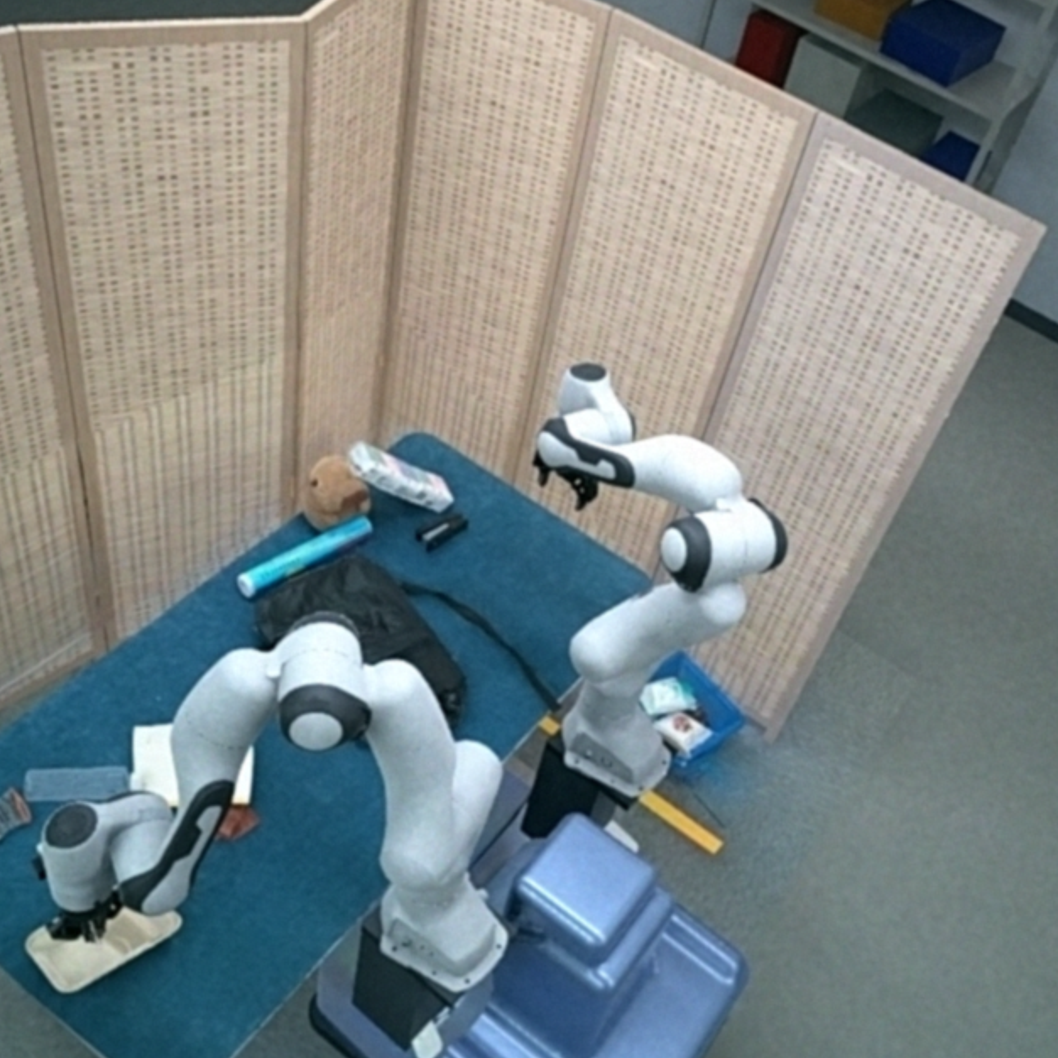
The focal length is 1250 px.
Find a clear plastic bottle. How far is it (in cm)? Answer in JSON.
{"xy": [46, 786], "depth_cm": 211.1}
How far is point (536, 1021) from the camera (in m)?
2.383
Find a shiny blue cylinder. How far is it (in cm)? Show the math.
Position in the image: (316, 553)
Endpoints: (240, 588), (368, 524)
Span in pixels = sqrt((368 - 240)^2 + (588 - 524)^2) = 143 px
True span ≈ 30.0 cm
Depth = focal length * true span / span in pixels = 1250 * 30.0 / 143 = 262.2 cm
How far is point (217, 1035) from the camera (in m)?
1.944
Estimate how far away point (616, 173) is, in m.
2.741
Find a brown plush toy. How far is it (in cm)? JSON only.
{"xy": [332, 507], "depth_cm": 260.0}
